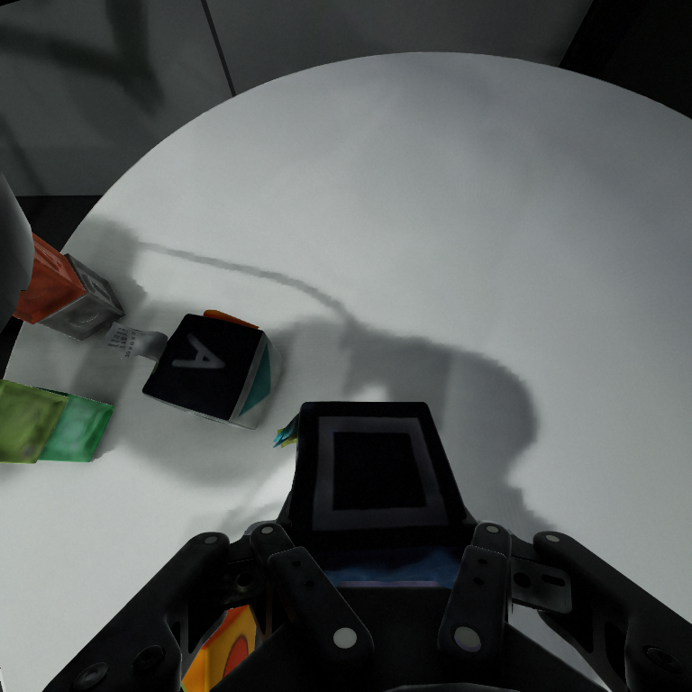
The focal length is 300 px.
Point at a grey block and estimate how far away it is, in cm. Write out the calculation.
Position in the image: (73, 316)
Edge pixels: (72, 337), (98, 274)
Size in pixels = sqrt((98 - 72)**2 + (337 - 274)**2) = 68 px
True size ~ 7.4 cm
Depth = focal length * true size / size in pixels = 300 * 7.4 / 68 = 32.6 cm
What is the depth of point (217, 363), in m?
0.236
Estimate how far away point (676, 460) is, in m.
0.283
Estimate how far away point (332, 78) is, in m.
0.471
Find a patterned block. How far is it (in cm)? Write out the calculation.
Position in the image: (198, 362)
Edge pixels: (170, 406), (208, 309)
Size in pixels = sqrt((208 - 170)**2 + (406 - 309)**2) = 104 px
True size ~ 8.3 cm
Depth = focal length * true size / size in pixels = 300 * 8.3 / 104 = 23.9 cm
